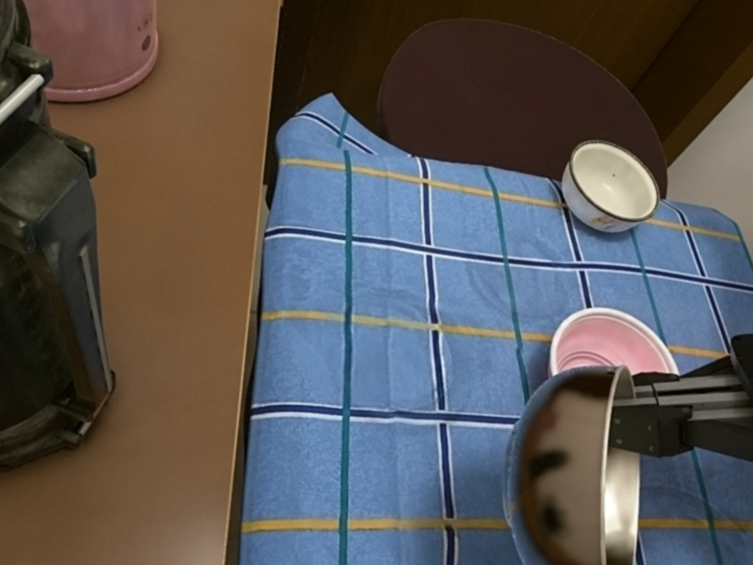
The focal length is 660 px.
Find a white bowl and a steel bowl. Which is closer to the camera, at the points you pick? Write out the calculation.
White bowl: at (589, 188), depth ≈ 73.5 cm
Steel bowl: at (565, 473), depth ≈ 30.7 cm
Depths: 30.7 < 73.5
Closer to the camera: steel bowl
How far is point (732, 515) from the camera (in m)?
0.56
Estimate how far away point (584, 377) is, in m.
0.34
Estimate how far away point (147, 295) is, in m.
0.46
